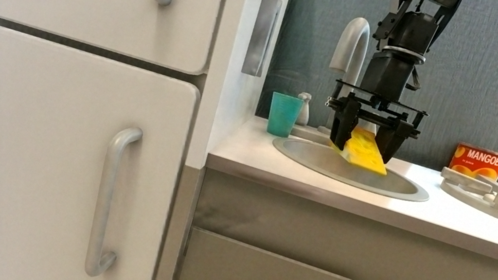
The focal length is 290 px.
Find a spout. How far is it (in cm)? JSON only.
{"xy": [355, 52], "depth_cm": 38.9}
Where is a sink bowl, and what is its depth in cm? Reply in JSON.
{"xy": [350, 174], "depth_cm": 36.8}
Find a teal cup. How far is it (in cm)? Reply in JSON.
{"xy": [280, 110], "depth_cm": 35.0}
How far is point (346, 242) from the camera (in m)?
0.22
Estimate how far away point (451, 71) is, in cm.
45.0
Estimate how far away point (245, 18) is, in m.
0.20
